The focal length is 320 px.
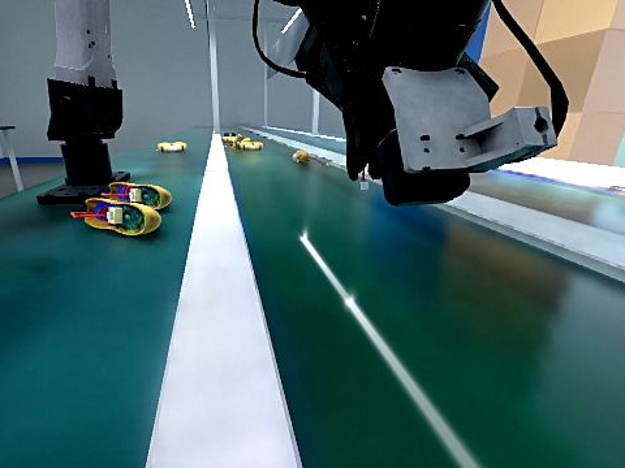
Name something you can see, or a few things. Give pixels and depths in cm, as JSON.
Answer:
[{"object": "yellow shell", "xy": [134, 225], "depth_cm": 27.8}, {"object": "white rail", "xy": [206, 420], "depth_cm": 11.2}]

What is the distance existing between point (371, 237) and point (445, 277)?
0.096 metres

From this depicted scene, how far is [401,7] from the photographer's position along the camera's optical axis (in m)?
0.177

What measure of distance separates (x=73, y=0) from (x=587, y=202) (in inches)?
30.26

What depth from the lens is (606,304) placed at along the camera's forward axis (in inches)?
9.50

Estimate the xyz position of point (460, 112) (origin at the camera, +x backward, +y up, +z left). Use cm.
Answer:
(-18.1, 6.4, -7.7)

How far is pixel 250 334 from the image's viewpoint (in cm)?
16.0

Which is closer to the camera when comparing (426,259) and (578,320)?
(578,320)

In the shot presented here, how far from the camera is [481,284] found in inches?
10.19

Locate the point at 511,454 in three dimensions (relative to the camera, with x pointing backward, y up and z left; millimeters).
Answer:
(-128, -81, -72)

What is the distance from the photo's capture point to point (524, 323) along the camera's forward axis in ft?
0.697

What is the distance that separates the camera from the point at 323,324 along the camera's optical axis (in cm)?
19.4

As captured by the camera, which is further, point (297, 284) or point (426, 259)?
point (426, 259)

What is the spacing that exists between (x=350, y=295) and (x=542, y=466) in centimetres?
12.4

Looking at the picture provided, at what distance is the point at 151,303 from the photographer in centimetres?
18.4

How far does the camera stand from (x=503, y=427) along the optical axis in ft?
0.456

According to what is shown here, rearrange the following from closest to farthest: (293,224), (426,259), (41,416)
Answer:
1. (41,416)
2. (426,259)
3. (293,224)

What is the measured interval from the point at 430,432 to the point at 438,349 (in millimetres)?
56
